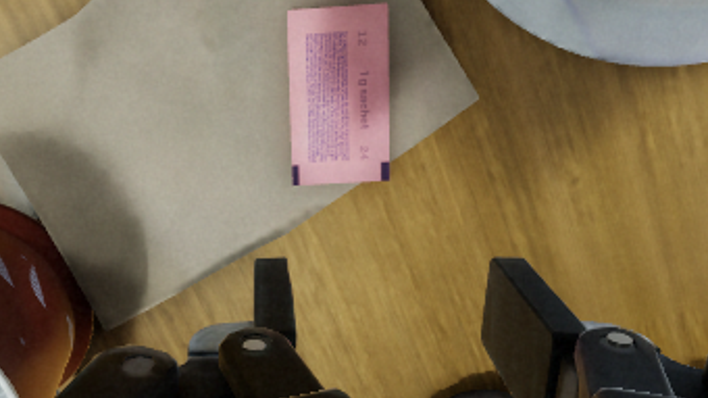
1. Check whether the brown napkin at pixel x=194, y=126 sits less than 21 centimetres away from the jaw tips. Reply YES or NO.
YES
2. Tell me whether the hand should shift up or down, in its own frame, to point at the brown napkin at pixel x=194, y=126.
up
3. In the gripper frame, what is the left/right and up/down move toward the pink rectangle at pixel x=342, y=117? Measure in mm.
right: 3, up: 16
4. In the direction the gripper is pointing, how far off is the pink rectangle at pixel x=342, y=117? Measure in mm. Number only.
106
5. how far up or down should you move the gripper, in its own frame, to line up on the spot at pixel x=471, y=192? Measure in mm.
down: 13
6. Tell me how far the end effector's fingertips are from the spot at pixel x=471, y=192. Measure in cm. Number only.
12
